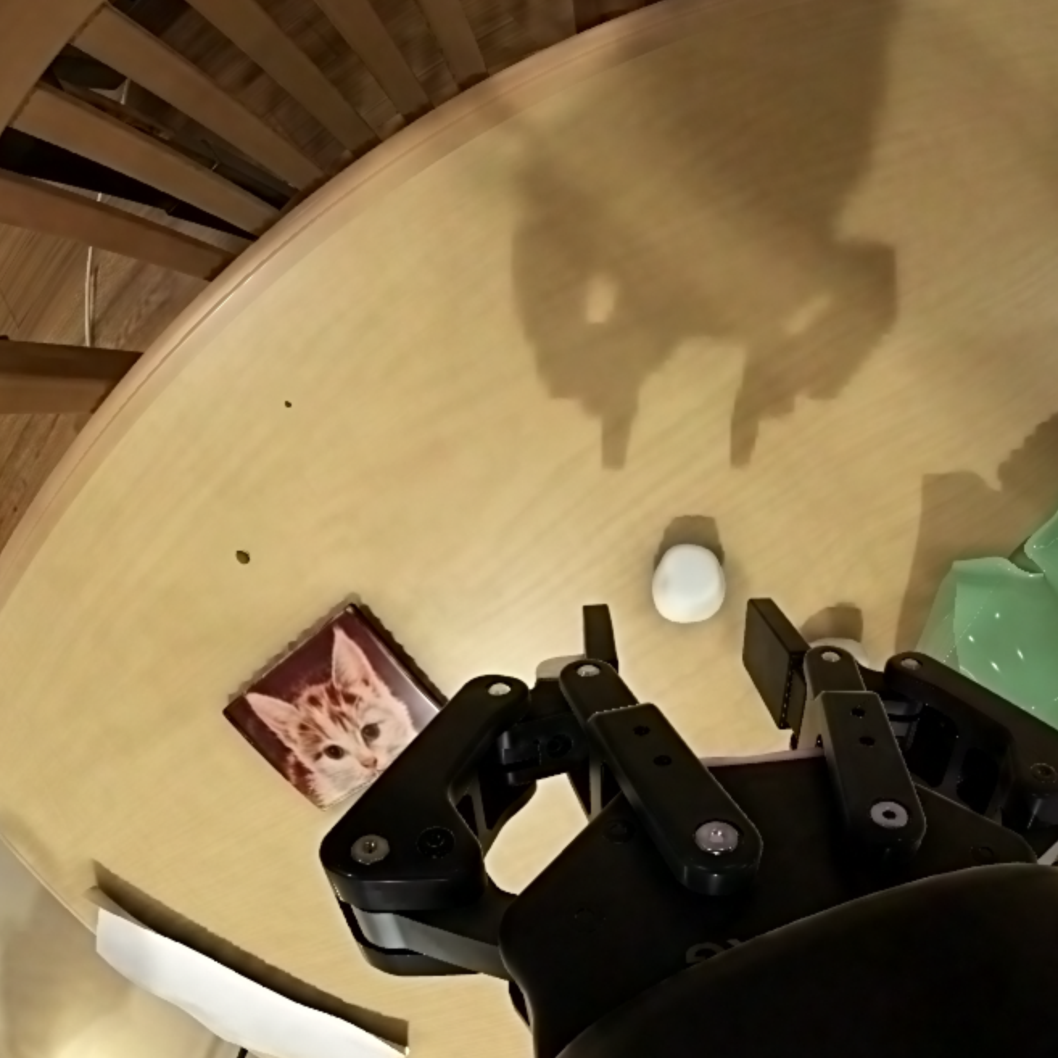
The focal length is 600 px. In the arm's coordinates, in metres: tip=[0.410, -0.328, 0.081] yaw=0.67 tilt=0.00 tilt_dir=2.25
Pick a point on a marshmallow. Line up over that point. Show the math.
Marshmallow: at (699, 578)
Going straight down, the gripper lands at: (646, 556)
Offset right in the picture ≈ 0.017 m
Offset up in the picture ≈ -0.001 m
Picture right, in the arm's axes = (cos(yaw), sin(yaw)) = (cos(0.67), sin(0.67)) = (0.784, 0.621)
Picture up, in the arm's axes = (-sin(yaw), cos(yaw)) = (-0.621, 0.784)
Move = offset right × picture right + offset up × picture up = 0.017 × (0.784, 0.621) + (-0.001) × (-0.621, 0.784) = (0.014, 0.010) m
New position = tip + move = (0.410, -0.328) + (0.014, 0.010) = (0.424, -0.318) m
Distance to move = √(0.014² + 0.010²) = 0.017 m
Lined up already (within 0.02 m)? 0.017 < 0.02, so yes
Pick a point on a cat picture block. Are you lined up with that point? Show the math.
Cat picture block: at (350, 672)
Going straight down, the gripper lands at: (646, 556)
Offset right in the picture ≈ -0.127 m
Offset up in the picture ≈ -0.043 m
Picture right, in the arm's axes = (cos(yaw), sin(yaw)) = (cos(0.67), sin(0.67)) = (0.784, 0.621)
Picture up, in the arm's axes = (-sin(yaw), cos(yaw)) = (-0.621, 0.784)
Move = offset right × picture right + offset up × picture up = -0.127 × (0.784, 0.621) + (-0.043) × (-0.621, 0.784) = (-0.073, -0.113) m
New position = tip + move = (0.410, -0.328) + (-0.073, -0.113) = (0.337, -0.441) m
Distance to move = √((-0.073)² + (-0.113)²) = 0.135 m
Lined up (within 0.02 m)? 0.135 ≥ 0.02, so no
